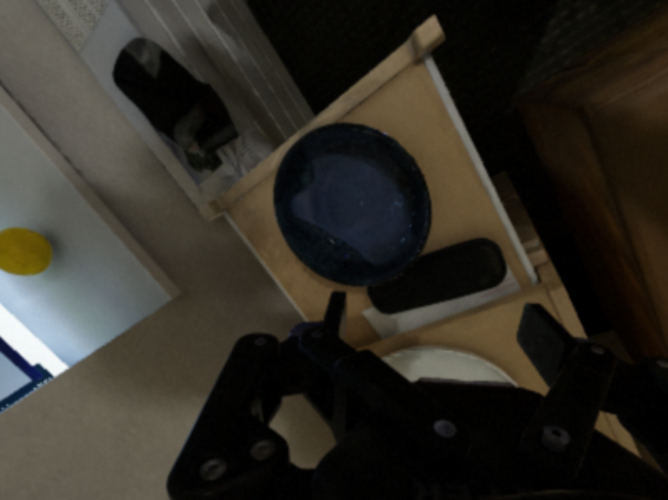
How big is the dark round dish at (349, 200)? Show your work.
Actual span ~ 18.7 cm
Opposite edges: (352, 122), (352, 286)
Span in the image = 286 - 122 = 164 px
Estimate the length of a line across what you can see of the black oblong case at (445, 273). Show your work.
Actual span ~ 17.9 cm
Opposite edges: (367, 296), (503, 257)
Span in the image = sqrt((503 - 367)**2 + (296 - 257)**2) = 141 px
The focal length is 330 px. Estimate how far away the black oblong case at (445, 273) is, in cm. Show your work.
Depth = focal length * actual span / span in the image = 330 * 17.9 / 141 = 41.9 cm
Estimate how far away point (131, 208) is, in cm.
50.9
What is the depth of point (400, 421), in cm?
7.8
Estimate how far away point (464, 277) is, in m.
0.41
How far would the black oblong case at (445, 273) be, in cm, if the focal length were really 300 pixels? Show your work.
Depth = focal length * actual span / span in the image = 300 * 17.9 / 141 = 38.1 cm
